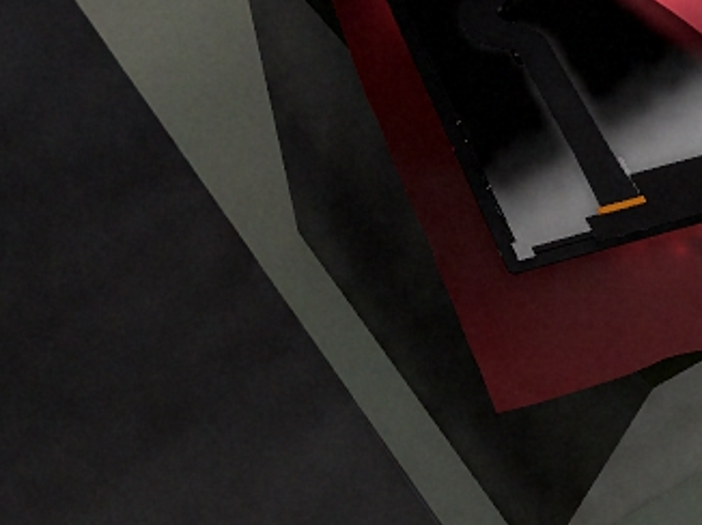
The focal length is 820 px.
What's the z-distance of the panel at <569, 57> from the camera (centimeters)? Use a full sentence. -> In this image, the depth of the panel at <569, 57> is roughly 33.6cm.
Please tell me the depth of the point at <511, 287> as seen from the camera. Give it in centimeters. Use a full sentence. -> From the viewpoint of this photo, the point at <511, 287> is 28.4cm away.
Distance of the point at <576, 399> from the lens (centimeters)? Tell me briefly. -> The camera depth at the point at <576, 399> is 32.3cm.
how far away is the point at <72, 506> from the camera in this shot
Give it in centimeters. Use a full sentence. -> The estimated depth of the point at <72, 506> from the camera is 29.2cm.
